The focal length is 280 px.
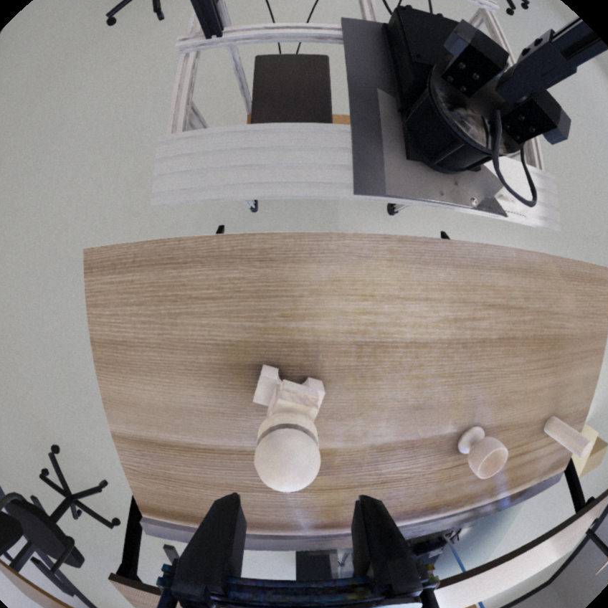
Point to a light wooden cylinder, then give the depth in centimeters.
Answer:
[577, 447], 22.9 centimeters

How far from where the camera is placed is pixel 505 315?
0.280m

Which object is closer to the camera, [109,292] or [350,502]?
[109,292]

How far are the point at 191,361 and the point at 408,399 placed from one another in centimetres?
23.8

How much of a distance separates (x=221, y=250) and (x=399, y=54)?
27.6 centimetres

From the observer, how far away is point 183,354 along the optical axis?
0.272 m

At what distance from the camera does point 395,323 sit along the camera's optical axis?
0.275 m

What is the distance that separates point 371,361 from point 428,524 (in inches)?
12.13

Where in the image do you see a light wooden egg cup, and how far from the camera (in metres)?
(490,452), 0.240 metres

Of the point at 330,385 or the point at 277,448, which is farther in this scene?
the point at 330,385

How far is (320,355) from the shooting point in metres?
0.277

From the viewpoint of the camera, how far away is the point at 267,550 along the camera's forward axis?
1.000 ft

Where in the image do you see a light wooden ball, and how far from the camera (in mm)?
(295, 452), 145 mm

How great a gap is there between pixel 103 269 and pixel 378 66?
0.376m

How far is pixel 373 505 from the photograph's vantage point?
9.5 cm

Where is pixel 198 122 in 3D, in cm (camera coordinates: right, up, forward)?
(-13.5, 23.9, 30.2)

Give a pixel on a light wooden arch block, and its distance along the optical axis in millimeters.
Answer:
(262, 394), 247 millimeters

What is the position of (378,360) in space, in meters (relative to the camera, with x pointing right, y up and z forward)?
(0.077, -0.057, 0.280)

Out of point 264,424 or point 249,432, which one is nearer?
point 264,424

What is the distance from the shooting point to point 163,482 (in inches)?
11.56

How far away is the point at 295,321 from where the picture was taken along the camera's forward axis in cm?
27.1
